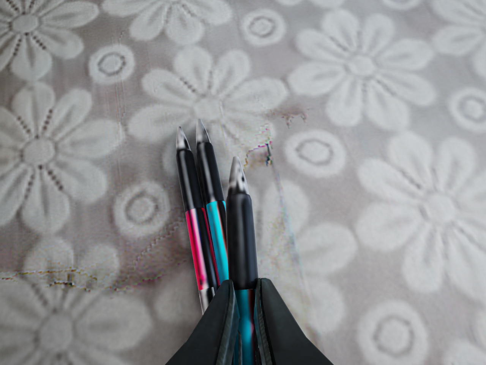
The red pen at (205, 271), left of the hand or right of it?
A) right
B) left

B)

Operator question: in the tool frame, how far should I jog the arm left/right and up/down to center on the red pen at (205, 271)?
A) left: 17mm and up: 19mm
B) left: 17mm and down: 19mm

B)

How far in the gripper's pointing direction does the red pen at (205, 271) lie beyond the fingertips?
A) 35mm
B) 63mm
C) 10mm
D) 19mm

A)

